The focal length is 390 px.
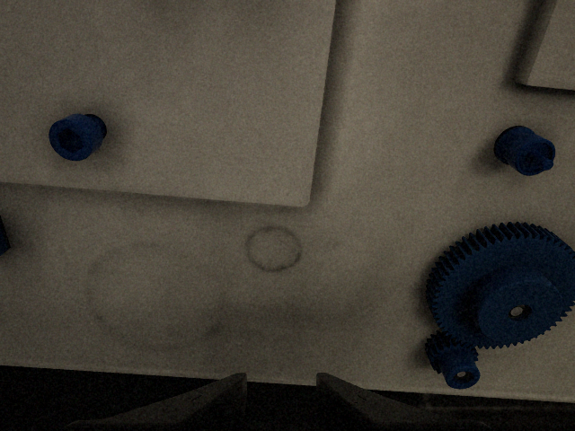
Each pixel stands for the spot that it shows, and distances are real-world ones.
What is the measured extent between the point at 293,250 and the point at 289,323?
0.137 feet

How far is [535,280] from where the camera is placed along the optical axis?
14.8cm

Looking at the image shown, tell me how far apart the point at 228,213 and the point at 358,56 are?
0.251 ft

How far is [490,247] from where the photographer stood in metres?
0.153

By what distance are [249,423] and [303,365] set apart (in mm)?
65

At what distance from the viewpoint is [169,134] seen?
129mm

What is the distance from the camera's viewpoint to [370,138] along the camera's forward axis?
0.469 ft

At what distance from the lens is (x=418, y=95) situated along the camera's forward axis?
136mm

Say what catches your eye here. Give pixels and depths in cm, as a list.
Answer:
- small blue cylinder (86,134): 11.4 cm
- short blue cylinder (536,156): 12.8 cm
- large blue gear (508,265): 15.7 cm
- small blue gear (453,362): 17.4 cm

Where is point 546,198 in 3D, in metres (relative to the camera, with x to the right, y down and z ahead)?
(0.103, -0.007, 0.154)

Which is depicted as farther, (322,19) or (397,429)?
(322,19)

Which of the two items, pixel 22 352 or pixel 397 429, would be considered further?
pixel 22 352

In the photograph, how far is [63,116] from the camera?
12.6cm

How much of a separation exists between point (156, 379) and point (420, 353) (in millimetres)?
142

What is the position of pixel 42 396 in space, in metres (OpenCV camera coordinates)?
(-0.140, 0.103, 0.221)

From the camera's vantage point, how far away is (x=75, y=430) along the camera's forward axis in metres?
0.084

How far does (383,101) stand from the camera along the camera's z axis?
0.137 meters

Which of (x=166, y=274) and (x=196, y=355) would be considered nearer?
(x=166, y=274)
